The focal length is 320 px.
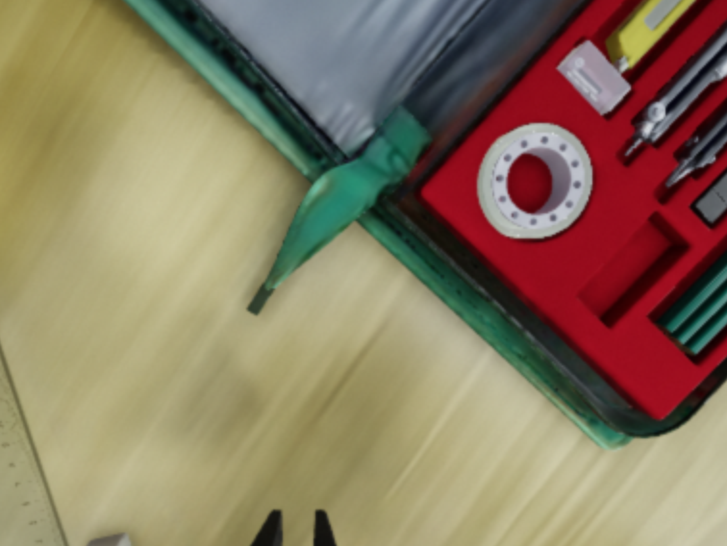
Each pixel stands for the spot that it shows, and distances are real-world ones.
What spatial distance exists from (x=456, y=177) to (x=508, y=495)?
0.522ft

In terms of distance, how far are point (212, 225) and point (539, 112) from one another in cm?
14.1

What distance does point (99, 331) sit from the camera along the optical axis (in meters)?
0.13

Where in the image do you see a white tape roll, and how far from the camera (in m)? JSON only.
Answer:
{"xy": [526, 141], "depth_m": 0.130}

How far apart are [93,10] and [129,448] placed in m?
0.19

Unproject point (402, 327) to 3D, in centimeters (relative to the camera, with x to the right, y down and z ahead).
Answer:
(1.6, 2.5, 15.1)

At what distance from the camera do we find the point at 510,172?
0.464ft

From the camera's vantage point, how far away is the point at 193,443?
14.1 cm

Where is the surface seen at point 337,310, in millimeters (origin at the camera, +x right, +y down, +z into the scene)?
(-14, 17, 145)

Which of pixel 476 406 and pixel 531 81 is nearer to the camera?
pixel 531 81

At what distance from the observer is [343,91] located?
119 millimetres

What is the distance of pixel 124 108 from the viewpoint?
11.7 centimetres

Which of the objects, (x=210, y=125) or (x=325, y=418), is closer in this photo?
(x=210, y=125)

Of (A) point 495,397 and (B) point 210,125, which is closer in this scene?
(B) point 210,125

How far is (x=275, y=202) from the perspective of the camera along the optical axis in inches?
5.26

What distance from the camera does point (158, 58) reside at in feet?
0.39

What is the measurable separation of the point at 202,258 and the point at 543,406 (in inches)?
6.96

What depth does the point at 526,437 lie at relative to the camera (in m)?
0.17
